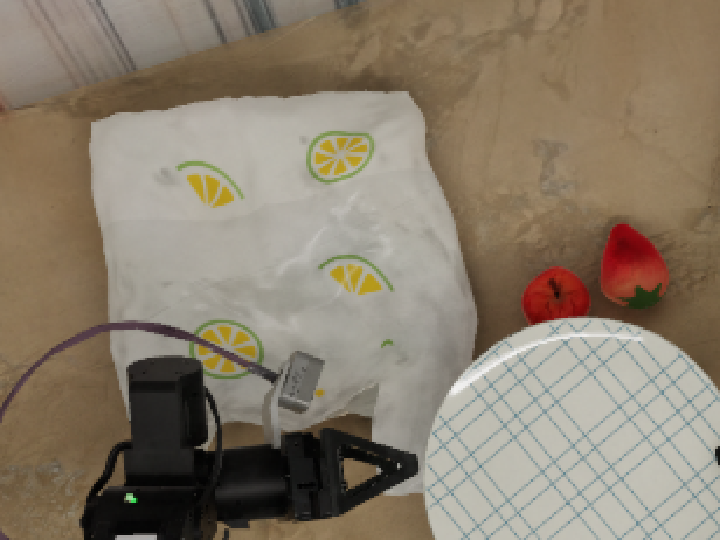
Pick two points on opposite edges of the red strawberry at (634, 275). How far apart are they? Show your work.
Real size ≈ 7.1 cm
Opposite edges: (634, 229), (634, 307)
Size in the image = 307 - 229 = 78 px
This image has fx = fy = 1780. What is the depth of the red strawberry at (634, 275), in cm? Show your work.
Distance = focal length · real size / size in the image = 1780 · 7.1 / 78 = 162.0 cm
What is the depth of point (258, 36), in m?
1.664
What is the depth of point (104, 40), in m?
1.600
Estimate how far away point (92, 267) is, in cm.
162.5
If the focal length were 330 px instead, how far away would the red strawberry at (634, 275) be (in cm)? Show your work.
Distance = focal length · real size / size in the image = 330 · 7.1 / 78 = 30.0 cm
